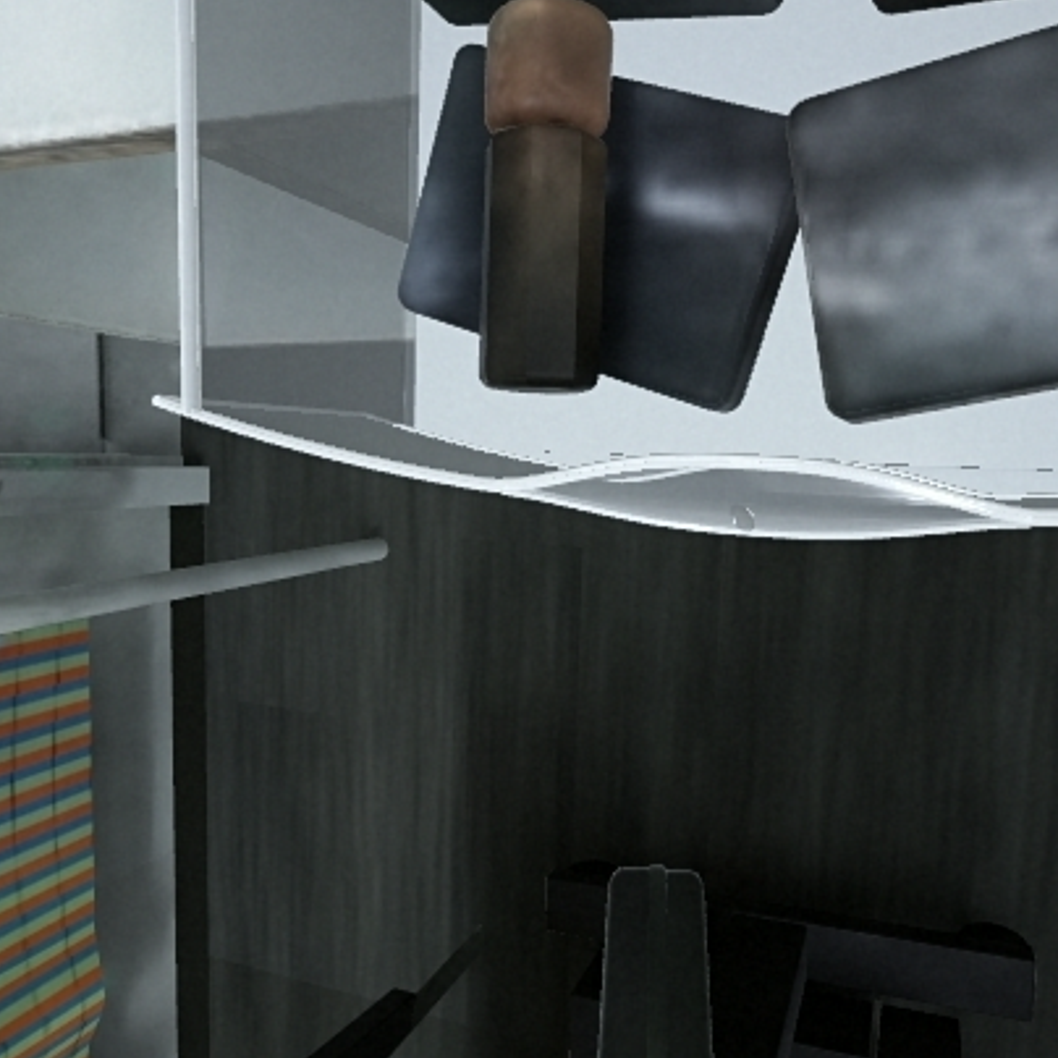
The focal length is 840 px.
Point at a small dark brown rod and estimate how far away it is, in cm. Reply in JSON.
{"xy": [530, 69], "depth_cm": 10.0}
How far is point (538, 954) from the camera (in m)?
1.132
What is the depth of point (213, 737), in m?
1.265
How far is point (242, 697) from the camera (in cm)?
124.3
